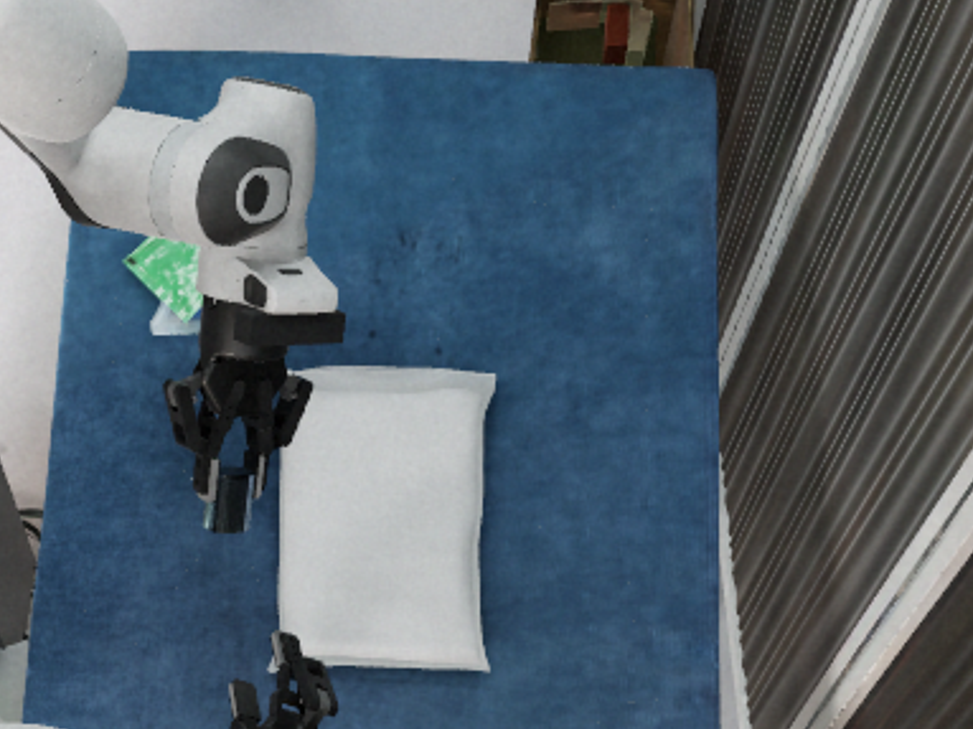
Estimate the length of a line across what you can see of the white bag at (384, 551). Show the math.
True size ≈ 27.1 cm
Endpoints: (383, 665), (388, 368)
Apparent size = √((388 - 383)² + (665 - 368)²) = 297 px
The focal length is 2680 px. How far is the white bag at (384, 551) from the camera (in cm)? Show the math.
Distance from the camera = focal length · true size / apparent size = 2680 · 27.1 / 297 = 244.5 cm
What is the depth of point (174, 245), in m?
2.458
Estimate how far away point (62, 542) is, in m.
2.362
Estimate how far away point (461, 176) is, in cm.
250.4
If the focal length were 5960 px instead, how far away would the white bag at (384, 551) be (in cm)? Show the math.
Distance from the camera = focal length · true size / apparent size = 5960 · 27.1 / 297 = 543.8 cm
